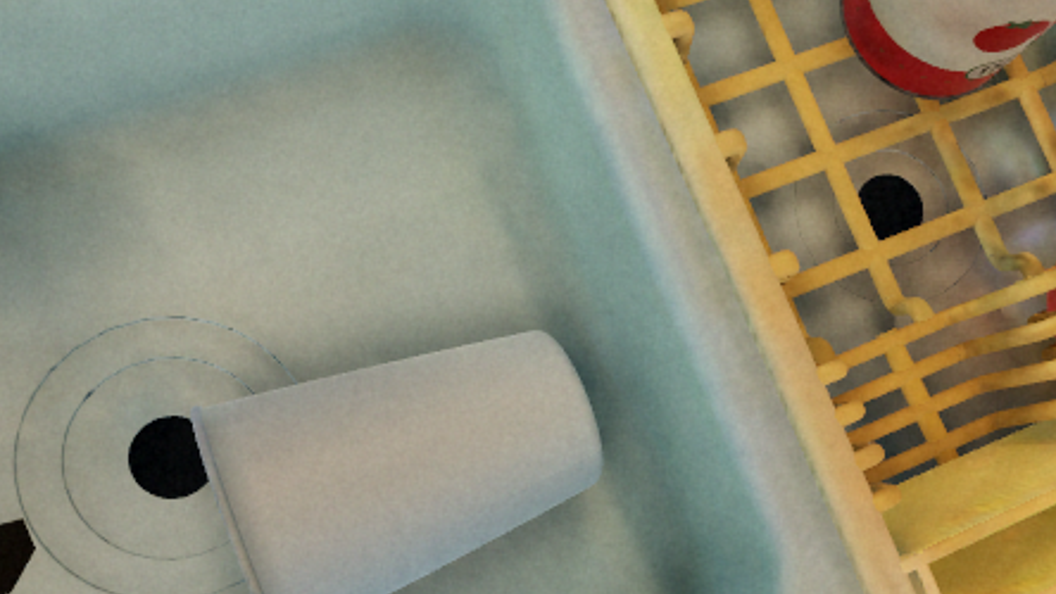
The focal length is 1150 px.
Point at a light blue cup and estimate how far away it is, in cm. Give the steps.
Location: (467, 416)
Opposite edges: (228, 532), (587, 398)
Size in pixels = √((587 − 228)² + (532 − 398)²) = 383 px
Actual size ≈ 7.0 cm
Distance = focal length × actual size / size in pixels = 1150 × 7.0 / 383 = 21.0 cm
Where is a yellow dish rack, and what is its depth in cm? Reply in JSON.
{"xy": [964, 552], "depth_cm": 24.1}
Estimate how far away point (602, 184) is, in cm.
22.7
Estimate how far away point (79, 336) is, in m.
0.250
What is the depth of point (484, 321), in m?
0.265
